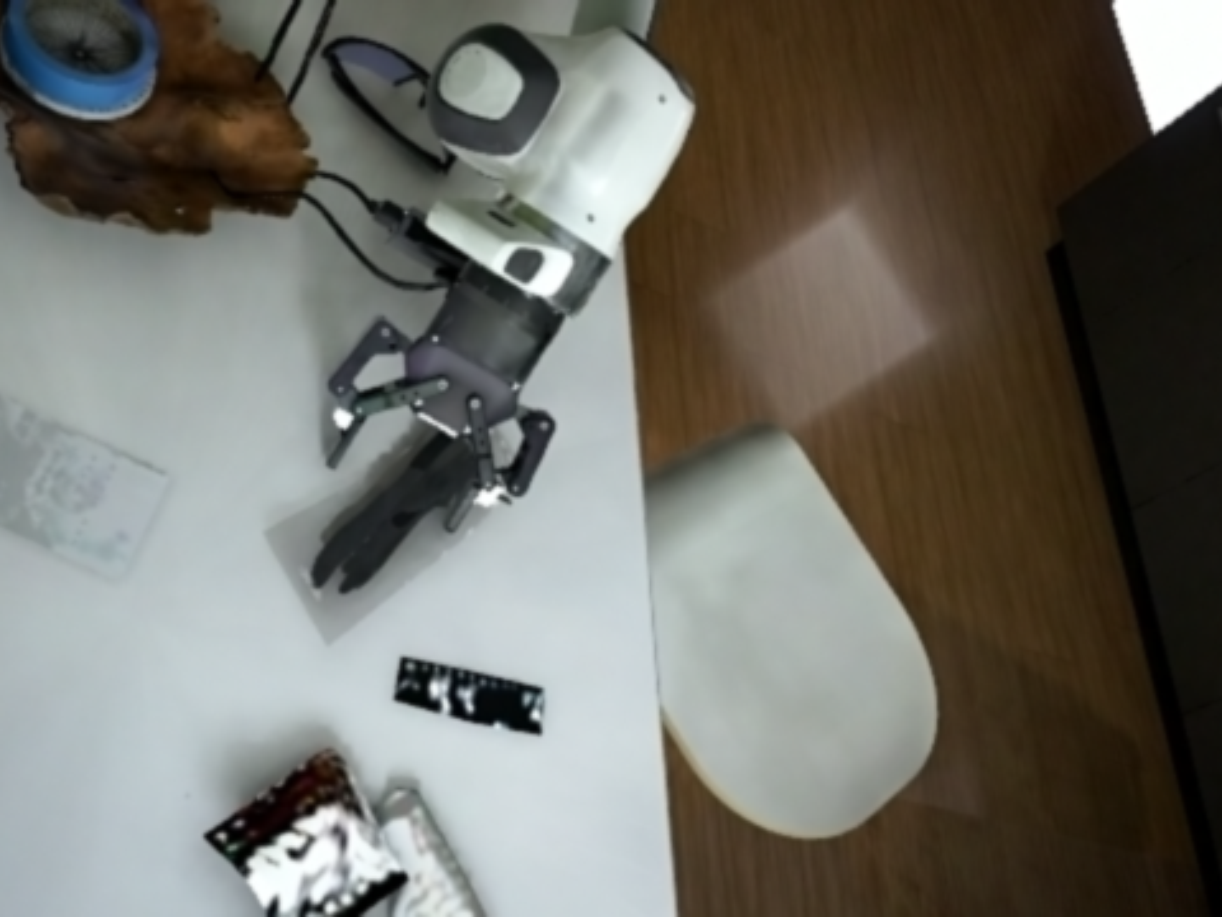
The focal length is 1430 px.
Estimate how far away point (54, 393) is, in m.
0.878
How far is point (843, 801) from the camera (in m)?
1.322
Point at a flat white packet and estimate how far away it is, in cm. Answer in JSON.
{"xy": [398, 824], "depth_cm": 86.2}
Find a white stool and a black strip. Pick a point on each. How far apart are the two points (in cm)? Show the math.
White stool: pixel (759, 610), depth ≈ 138.5 cm
Black strip: pixel (518, 714), depth ≈ 95.3 cm
Gap in the image plane ≈ 20.2 cm
Depth gap = 138.5 − 95.3 = 43.2 cm
Distance = √(gap in the image plane² + depth gap²) = √(20.2² + 43.2²) = 47.7 cm
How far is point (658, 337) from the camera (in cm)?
233.6
